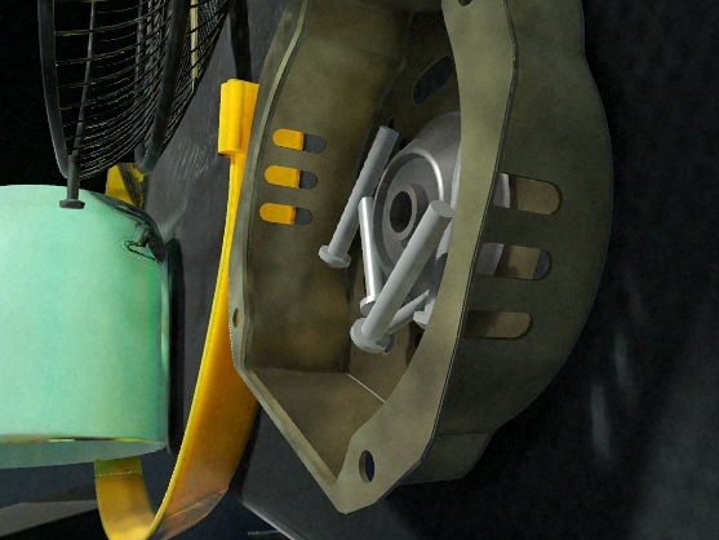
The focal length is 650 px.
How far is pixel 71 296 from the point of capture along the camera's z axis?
0.287 metres

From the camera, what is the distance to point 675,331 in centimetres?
8.5

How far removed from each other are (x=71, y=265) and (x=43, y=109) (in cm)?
25.3

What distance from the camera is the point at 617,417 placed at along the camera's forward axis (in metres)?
0.092

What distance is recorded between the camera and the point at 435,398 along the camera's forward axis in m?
0.083

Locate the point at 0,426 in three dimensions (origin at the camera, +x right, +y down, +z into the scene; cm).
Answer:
(-13.9, 6.1, 26.2)

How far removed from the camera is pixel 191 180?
13.07 inches

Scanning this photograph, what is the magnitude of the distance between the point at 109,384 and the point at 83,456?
101 mm

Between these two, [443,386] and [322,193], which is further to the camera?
[322,193]

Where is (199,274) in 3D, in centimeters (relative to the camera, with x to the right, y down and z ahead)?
(-7.3, 0.2, 30.1)

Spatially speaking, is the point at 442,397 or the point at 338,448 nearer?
the point at 442,397

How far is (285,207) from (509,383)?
0.122m

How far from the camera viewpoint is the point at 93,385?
28.2 centimetres

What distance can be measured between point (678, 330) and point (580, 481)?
0.029 meters

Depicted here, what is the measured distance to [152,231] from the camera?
335 millimetres

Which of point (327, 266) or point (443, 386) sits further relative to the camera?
point (327, 266)

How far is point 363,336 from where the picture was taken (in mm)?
127
